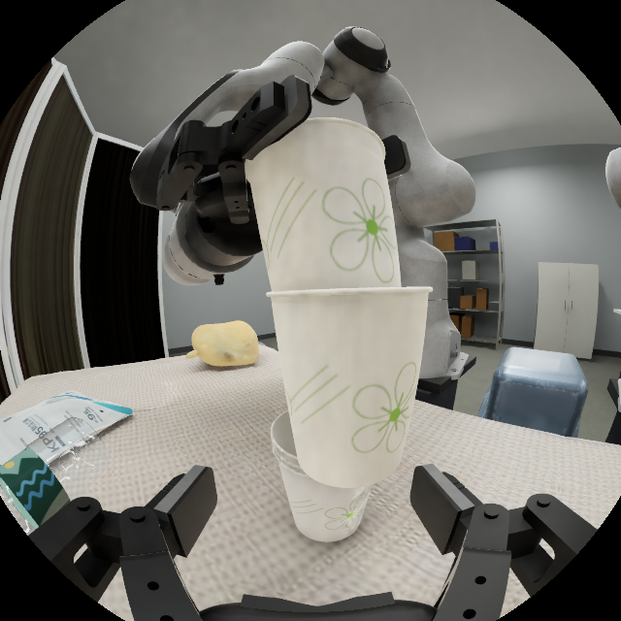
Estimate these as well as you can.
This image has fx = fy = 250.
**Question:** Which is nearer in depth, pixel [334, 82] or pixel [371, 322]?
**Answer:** pixel [371, 322]

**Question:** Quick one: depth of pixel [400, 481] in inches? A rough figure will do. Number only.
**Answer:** 7

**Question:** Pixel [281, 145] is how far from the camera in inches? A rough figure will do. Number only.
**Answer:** 3

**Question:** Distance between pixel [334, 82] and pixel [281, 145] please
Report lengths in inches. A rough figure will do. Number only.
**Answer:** 19

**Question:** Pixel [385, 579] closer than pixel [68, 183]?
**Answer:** Yep.

